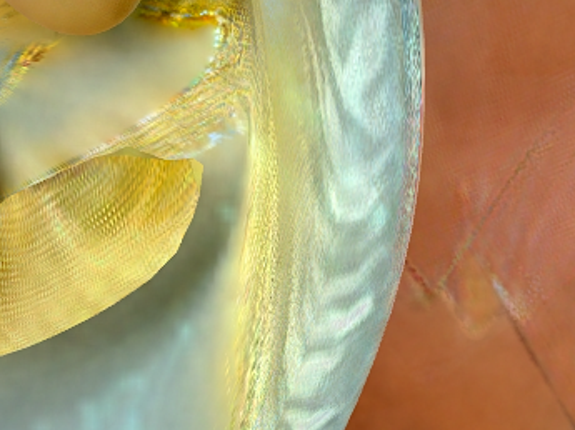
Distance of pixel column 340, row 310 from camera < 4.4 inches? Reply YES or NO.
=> NO
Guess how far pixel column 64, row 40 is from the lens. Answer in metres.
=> About 0.279 metres
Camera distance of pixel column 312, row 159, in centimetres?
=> About 17.0 centimetres
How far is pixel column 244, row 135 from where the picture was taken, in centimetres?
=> About 26.6 centimetres
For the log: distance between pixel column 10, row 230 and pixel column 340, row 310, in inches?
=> About 5.0 inches
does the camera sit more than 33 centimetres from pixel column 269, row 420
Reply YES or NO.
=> NO
